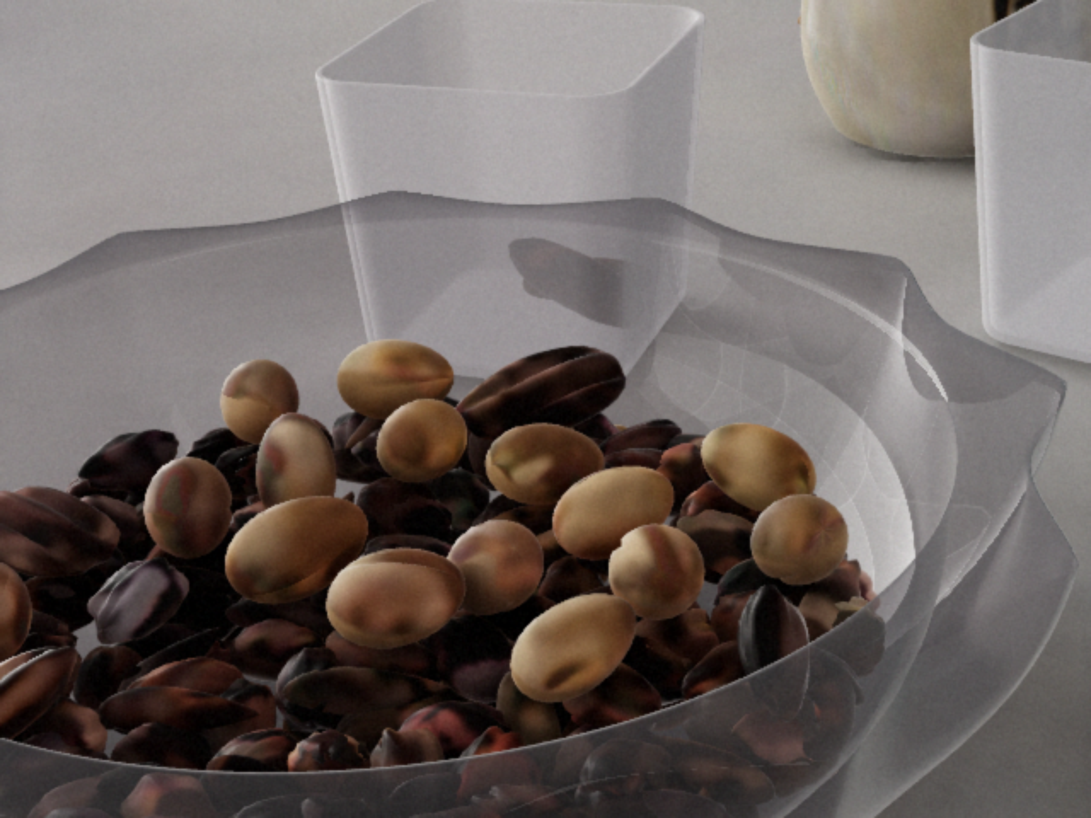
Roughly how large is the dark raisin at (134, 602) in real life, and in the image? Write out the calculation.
Physical size ~ 1.5 cm
Edges: (98, 639), (170, 567)
Size in pixels = sqrt((170 - 98)**2 + (639 - 567)**2) = 102 px
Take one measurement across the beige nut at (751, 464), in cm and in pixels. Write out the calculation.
Physical size ~ 1.4 cm
Edges: (712, 480), (801, 446)
Size in pixels = sqrt((801 - 712)**2 + (480 - 446)**2) = 95 px
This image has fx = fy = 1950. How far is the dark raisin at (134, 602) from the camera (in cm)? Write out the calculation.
Depth = focal length * physical size / size in pixels = 1950 * 1.5 / 102 = 28.7 cm
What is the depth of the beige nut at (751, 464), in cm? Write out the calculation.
Depth = focal length * physical size / size in pixels = 1950 * 1.4 / 95 = 28.7 cm
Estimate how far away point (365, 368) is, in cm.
31.6
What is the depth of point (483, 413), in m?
0.308
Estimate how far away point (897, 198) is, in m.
0.479
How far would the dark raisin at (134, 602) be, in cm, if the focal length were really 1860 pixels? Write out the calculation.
Depth = focal length * physical size / size in pixels = 1860 * 1.5 / 102 = 27.4 cm
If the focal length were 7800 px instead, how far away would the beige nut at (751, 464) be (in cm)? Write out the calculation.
Depth = focal length * physical size / size in pixels = 7800 * 1.4 / 95 = 114.9 cm
